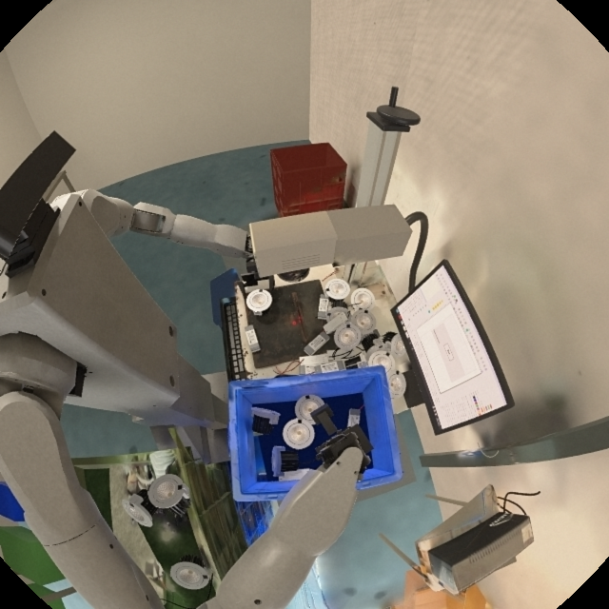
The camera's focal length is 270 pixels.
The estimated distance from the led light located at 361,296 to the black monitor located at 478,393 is 0.52 m.
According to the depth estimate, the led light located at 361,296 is 0.94 m from the camera.
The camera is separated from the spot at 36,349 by 0.22 m.
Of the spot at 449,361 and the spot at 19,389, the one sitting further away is the spot at 449,361.
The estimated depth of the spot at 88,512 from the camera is 0.19 m.
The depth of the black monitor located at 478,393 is 0.56 m.
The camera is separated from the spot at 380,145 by 0.53 m.
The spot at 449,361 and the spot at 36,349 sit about 0.85 m from each other.
